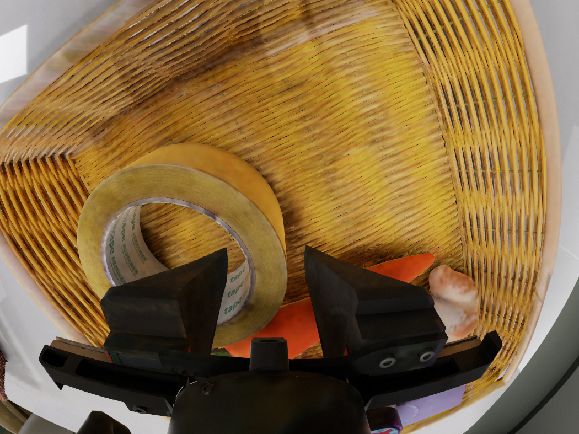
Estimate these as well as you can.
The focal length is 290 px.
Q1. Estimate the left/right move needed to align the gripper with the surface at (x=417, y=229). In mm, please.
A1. 103 mm right.

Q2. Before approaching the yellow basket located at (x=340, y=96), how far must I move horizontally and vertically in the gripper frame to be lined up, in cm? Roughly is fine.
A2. 4 cm right, 9 cm up.

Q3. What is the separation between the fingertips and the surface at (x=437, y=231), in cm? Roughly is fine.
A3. 12 cm.

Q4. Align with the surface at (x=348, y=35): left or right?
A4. Right.

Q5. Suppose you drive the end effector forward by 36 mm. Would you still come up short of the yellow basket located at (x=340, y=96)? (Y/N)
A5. N.

